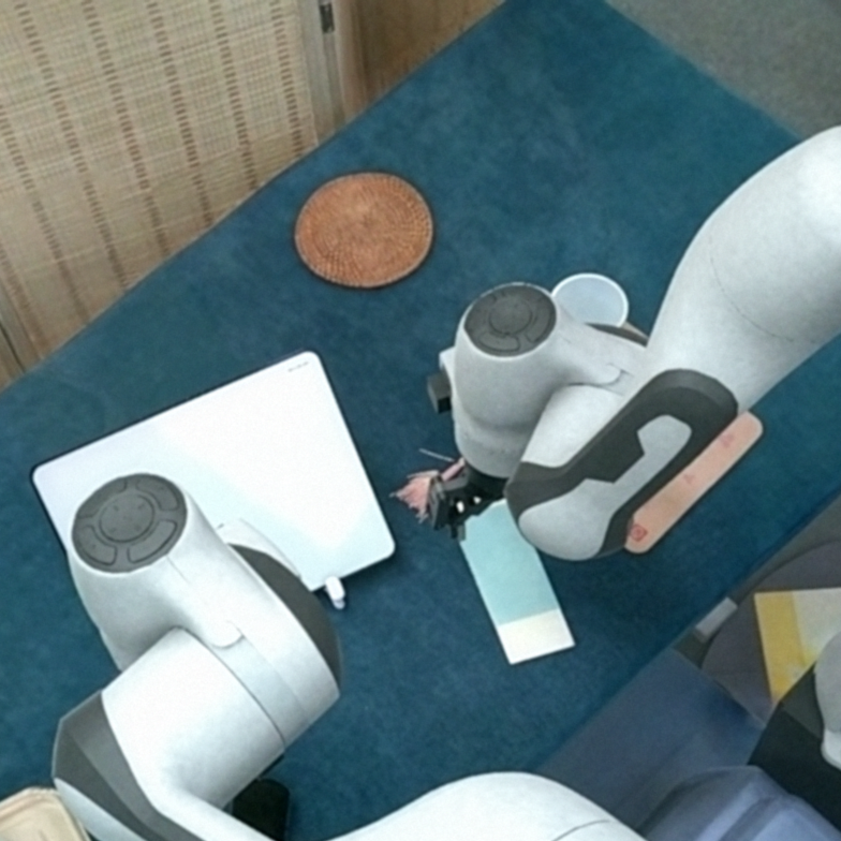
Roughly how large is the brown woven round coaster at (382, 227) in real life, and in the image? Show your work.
Physical span ≈ 15.2 cm
Opposite edges: (296, 230), (432, 230)
Apparent span = 432 − 296 = 136 px
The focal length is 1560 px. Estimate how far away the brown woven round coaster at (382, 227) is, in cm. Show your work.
Depth = focal length × physical span ÷ apparent span = 1560 × 15.2 ÷ 136 = 174.4 cm
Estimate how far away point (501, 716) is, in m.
1.484
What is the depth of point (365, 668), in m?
1.518
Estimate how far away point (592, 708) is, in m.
1.479
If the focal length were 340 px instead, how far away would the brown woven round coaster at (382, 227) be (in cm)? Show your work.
Depth = focal length × physical span ÷ apparent span = 340 × 15.2 ÷ 136 = 38.0 cm
